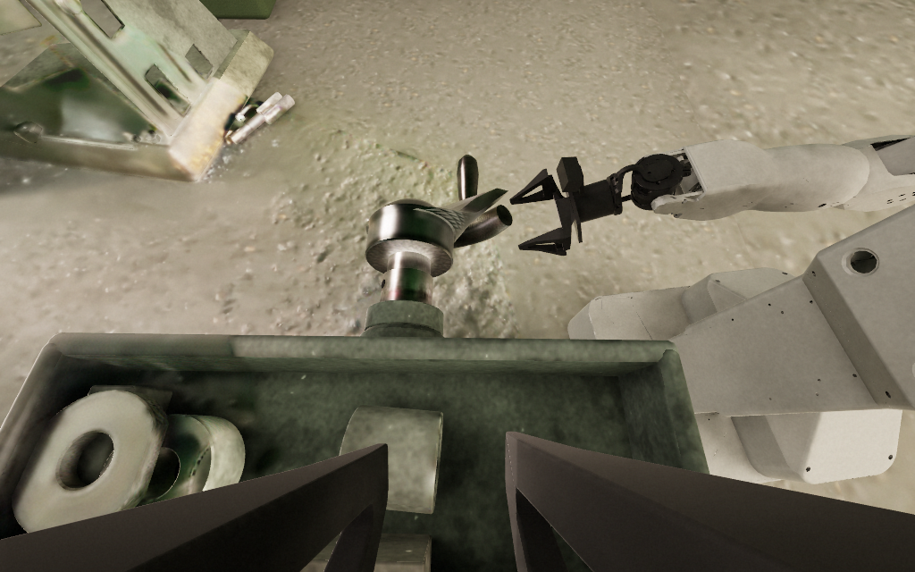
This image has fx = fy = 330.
The steel washer at x=144, y=426, left of the hand or right of it? Return JSON.
Answer: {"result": "left"}
The point at x=27, y=492, left of the hand or right of it? Return JSON.
Answer: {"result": "left"}
The point at x=405, y=316, left of the hand or right of it? Return JSON.
Answer: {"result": "left"}
